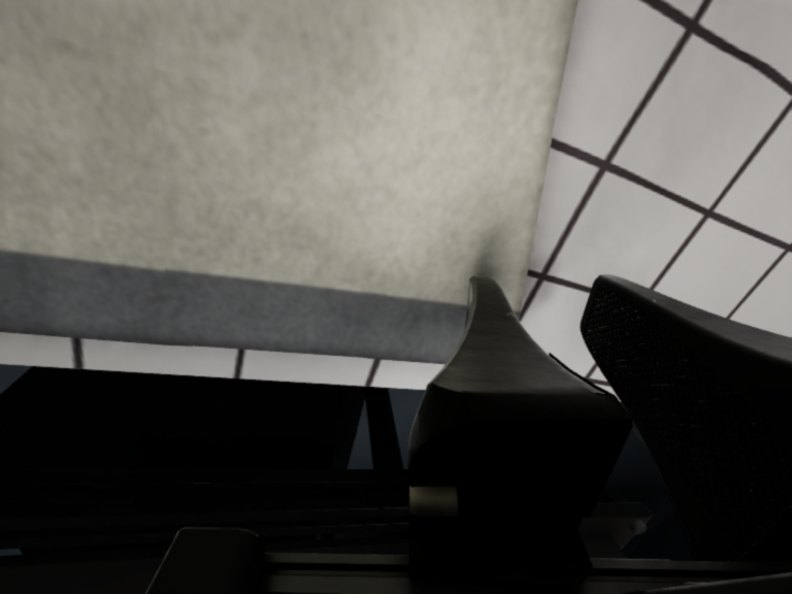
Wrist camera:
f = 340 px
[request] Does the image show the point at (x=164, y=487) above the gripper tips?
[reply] no
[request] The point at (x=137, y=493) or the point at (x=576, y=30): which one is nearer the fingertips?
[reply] the point at (x=576, y=30)
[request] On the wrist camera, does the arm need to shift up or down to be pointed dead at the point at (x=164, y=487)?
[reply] down
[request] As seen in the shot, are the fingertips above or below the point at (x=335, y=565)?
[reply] above
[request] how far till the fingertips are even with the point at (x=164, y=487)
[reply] around 3.0 centimeters
